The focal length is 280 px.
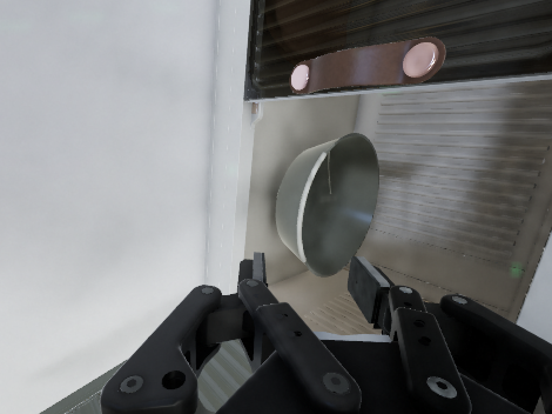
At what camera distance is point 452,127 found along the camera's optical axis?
0.388m

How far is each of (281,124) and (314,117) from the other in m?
0.066

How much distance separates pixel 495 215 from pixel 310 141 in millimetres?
239

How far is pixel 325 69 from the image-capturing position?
175mm

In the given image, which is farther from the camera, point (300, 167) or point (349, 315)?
point (349, 315)

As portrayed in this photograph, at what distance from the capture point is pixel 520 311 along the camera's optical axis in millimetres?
137

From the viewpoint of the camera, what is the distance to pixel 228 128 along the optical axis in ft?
0.860

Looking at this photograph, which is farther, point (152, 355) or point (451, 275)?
point (451, 275)

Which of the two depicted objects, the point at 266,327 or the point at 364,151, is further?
the point at 364,151

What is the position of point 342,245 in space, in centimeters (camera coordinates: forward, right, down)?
(40.8, 8.8, 5.5)

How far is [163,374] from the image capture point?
0.066m

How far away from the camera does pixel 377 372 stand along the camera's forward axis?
0.257 ft

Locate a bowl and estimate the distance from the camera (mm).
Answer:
(323, 193), 424 mm

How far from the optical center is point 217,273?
29.5 centimetres

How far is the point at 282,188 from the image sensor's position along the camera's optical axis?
0.320 m

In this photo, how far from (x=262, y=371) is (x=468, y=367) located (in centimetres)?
8.8

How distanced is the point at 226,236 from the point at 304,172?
0.106m

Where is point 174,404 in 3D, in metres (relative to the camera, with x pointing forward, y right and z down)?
(0.060, -0.025, 0.046)
